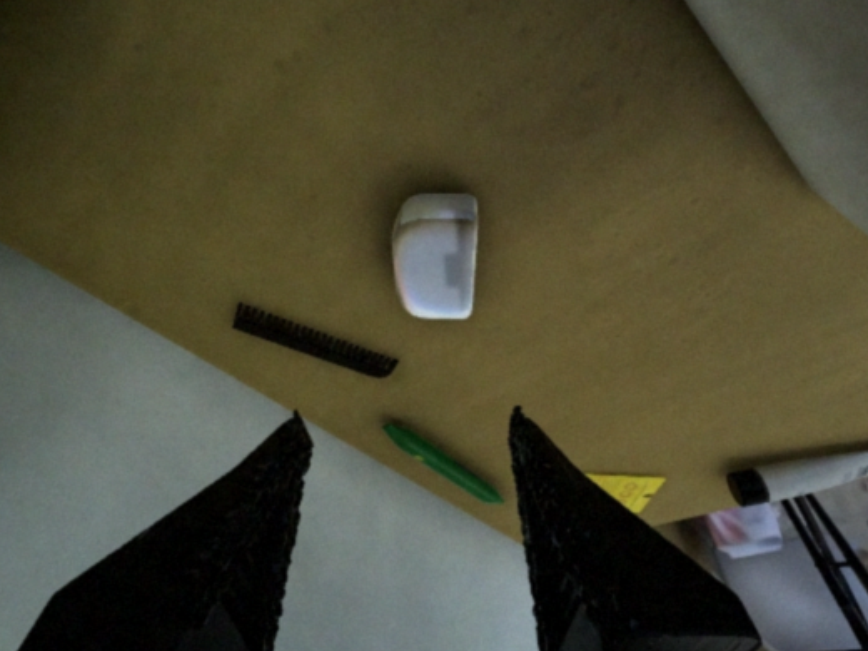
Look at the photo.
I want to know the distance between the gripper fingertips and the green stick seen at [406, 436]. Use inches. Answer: About 7 inches
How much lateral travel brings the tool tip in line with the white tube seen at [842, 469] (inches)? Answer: Right by 12 inches
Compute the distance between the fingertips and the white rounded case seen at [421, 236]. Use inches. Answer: About 3 inches
